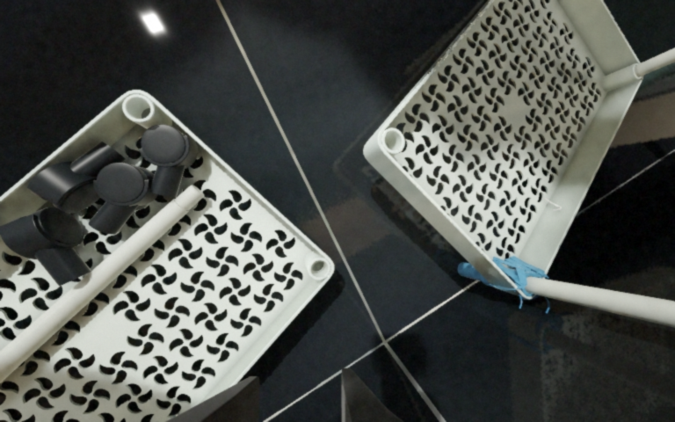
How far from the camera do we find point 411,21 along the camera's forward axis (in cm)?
24.8

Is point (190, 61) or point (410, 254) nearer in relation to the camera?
point (190, 61)

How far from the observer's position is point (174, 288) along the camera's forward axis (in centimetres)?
19.8

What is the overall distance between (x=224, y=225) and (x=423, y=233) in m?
0.204

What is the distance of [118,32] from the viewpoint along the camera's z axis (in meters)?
0.189

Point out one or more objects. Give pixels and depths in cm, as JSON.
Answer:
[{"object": "black castor", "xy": [170, 169], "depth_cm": 17.7}, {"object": "white perforated tray", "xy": [591, 22], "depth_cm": 27.8}, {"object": "white post", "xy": [616, 300], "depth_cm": 15.2}]

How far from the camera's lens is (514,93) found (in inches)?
9.91

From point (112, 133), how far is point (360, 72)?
218 mm

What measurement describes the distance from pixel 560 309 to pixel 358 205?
0.649 ft

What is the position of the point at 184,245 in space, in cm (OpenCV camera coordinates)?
(-13.5, 3.1, 20.7)

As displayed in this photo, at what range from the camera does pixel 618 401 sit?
13.6 centimetres

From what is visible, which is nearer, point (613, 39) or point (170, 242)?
point (170, 242)

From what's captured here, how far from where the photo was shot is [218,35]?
20.6 cm

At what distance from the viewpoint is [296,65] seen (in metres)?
0.222

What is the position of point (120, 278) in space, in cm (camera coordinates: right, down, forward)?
(-18.1, 5.6, 19.6)

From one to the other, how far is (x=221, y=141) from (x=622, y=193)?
499 millimetres

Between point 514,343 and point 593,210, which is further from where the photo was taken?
point 593,210

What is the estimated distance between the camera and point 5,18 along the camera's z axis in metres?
0.173
